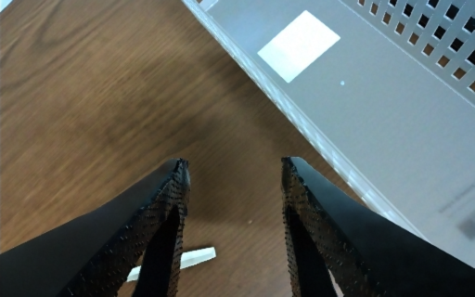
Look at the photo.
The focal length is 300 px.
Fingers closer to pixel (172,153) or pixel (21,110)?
pixel (172,153)
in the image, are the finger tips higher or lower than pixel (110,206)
higher
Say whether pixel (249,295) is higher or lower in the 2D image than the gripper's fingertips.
lower
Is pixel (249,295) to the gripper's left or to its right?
right
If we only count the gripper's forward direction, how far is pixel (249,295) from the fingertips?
4.5 centimeters
